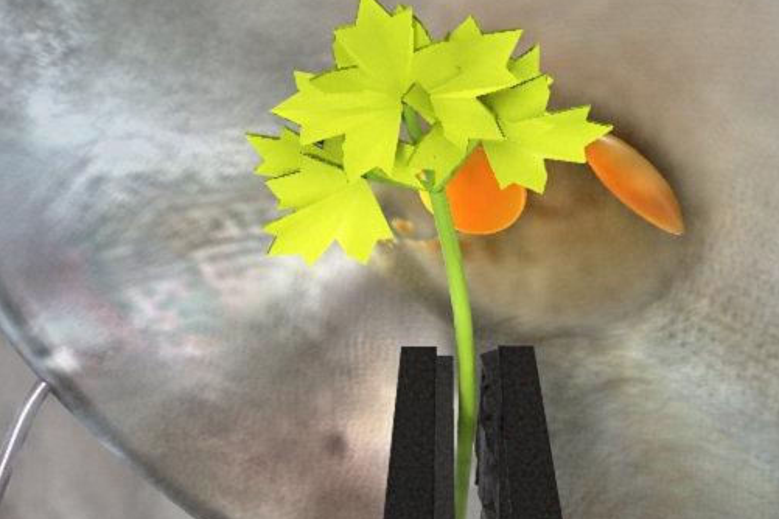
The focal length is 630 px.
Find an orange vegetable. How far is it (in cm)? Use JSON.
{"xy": [628, 182], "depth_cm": 15.0}
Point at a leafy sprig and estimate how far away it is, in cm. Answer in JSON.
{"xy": [384, 70], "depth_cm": 6.5}
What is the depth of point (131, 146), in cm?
14.8
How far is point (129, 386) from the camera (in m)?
0.18
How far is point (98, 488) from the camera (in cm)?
24.0
